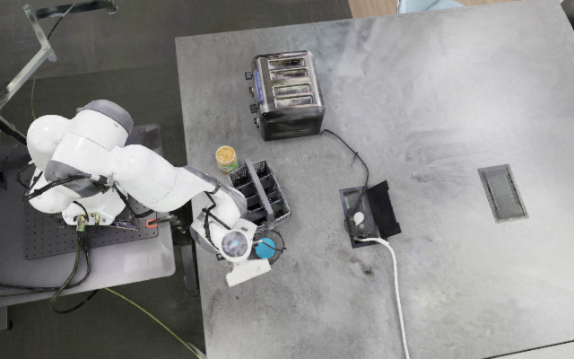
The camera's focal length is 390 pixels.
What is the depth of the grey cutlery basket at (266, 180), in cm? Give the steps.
Physical span ≈ 25.0 cm
Edges: (244, 162), (274, 226)
Span in the image = √((274 - 244)² + (226 - 162)²) = 71 px
Distance = focal length × physical span / span in the image = 390 × 25.0 / 71 = 137.3 cm
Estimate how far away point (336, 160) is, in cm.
155.1
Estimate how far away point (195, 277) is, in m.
2.230
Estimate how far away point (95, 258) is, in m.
1.382
